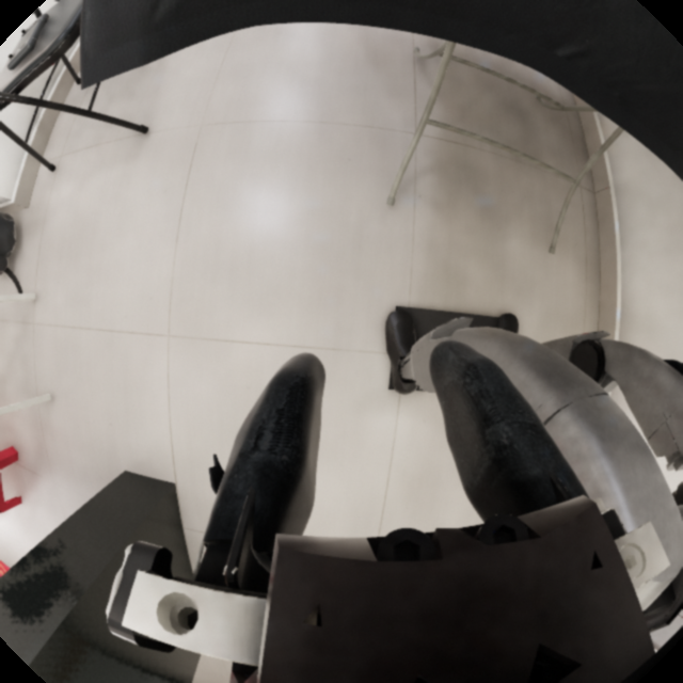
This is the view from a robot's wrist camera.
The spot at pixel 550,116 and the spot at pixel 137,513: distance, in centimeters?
My estimate is 174.0 cm.
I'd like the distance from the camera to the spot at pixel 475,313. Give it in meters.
Depth: 0.753 m.
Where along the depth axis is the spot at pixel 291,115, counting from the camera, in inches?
27.0 in, roughly.
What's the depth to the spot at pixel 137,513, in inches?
22.5 in.
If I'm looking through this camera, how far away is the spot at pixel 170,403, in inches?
It's about 29.0 in away.
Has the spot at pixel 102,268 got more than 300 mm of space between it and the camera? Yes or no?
Yes.
